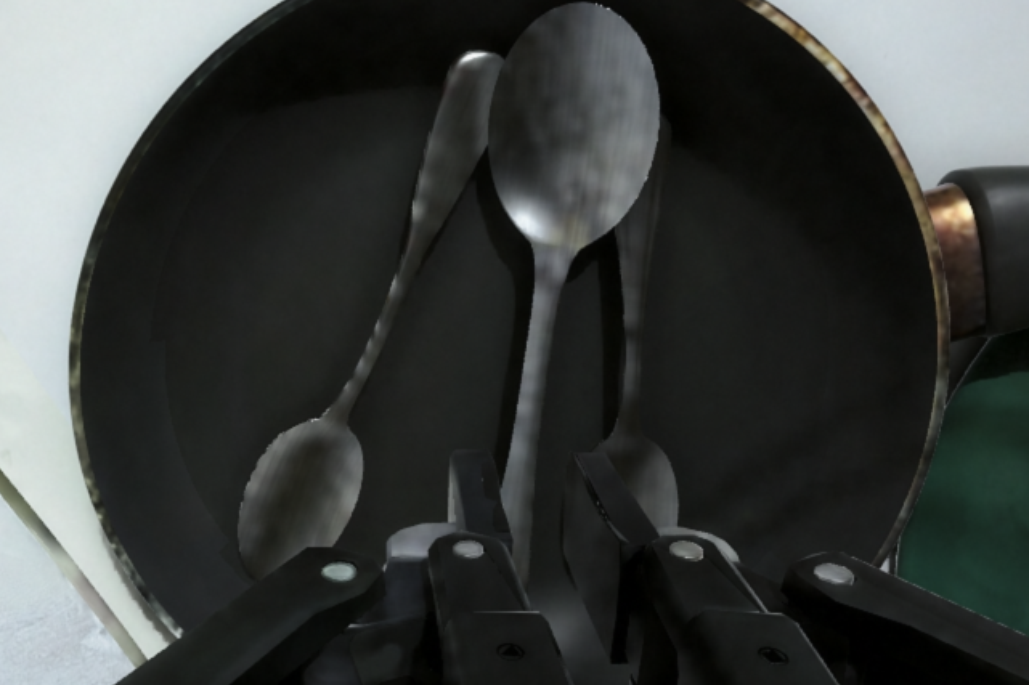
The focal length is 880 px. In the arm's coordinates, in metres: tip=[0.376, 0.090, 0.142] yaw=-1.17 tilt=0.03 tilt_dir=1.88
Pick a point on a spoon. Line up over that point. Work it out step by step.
Spoon: pixel (312, 496)
Going straight down, the gripper lands at: (489, 370)
Offset right in the picture ≈ -0.048 m
Offset up in the picture ≈ -0.036 m
Picture right, in the arm's axes = (cos(yaw), sin(yaw)) = (cos(-1.17), sin(-1.17)) = (0.390, -0.921)
Picture up, in the arm's axes = (-sin(yaw), cos(yaw)) = (0.921, 0.390)
Move = offset right × picture right + offset up × picture up = -0.048 × (0.390, -0.921) + (-0.036) × (0.921, 0.390) = (-0.052, 0.030) m
New position = tip + move = (0.376, 0.090) + (-0.052, 0.030) = (0.324, 0.120) m
Distance to move = √((-0.052)² + 0.030²) = 0.060 m
Lined up already (within 0.02 m)? 0.060 ≥ 0.02, so no
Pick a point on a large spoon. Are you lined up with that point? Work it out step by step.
Large spoon: pixel (548, 97)
Going straight down, the gripper lands at: (489, 370)
Offset right in the picture ≈ 0.009 m
Offset up in the picture ≈ 0.071 m
Picture right, in the arm's axes = (cos(yaw), sin(yaw)) = (cos(-1.17), sin(-1.17)) = (0.390, -0.921)
Picture up, in the arm's axes = (-sin(yaw), cos(yaw)) = (0.921, 0.390)
Move = offset right × picture right + offset up × picture up = 0.009 × (0.390, -0.921) + 0.071 × (0.921, 0.390) = (0.069, 0.019) m
New position = tip + move = (0.376, 0.090) + (0.069, 0.019) = (0.445, 0.109) m
Distance to move = √(0.069² + 0.019²) = 0.072 m
Lined up (within 0.02 m)? 0.072 ≥ 0.02, so no
